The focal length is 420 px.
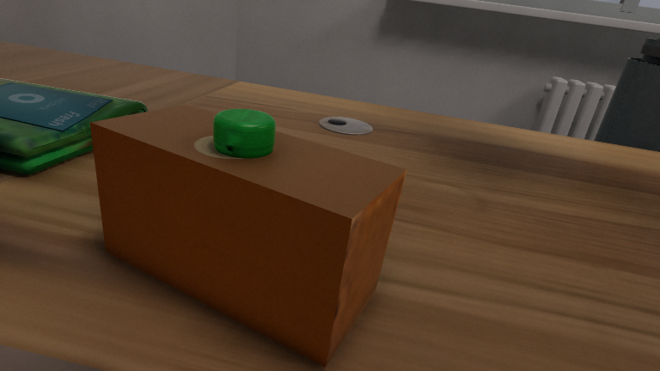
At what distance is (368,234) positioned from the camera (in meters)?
0.182

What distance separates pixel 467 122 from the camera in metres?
0.623

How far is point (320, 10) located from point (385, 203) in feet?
5.320

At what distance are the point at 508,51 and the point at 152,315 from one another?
65.54 inches

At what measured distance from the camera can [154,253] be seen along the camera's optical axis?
0.222m

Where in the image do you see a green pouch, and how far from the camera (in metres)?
(67, 110), 0.364 metres

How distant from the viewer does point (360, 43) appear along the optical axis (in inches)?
65.91

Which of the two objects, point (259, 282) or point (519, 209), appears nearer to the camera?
point (259, 282)

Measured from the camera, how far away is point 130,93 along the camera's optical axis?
1.797ft

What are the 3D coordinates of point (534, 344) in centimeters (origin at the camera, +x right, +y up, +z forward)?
(10.6, -8.2, 21.8)

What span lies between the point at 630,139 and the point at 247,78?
1473 mm

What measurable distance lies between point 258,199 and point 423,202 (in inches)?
8.33

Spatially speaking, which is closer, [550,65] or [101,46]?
[101,46]

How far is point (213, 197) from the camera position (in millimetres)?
188

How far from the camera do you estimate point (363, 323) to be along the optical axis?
0.217 m

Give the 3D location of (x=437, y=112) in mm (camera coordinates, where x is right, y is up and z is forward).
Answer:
(438, 295, 1719)

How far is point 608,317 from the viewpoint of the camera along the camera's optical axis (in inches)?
9.69

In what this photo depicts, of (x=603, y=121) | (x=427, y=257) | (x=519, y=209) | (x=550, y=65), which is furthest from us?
(x=550, y=65)

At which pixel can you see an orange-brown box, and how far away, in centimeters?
(299, 281), 17.9 centimeters
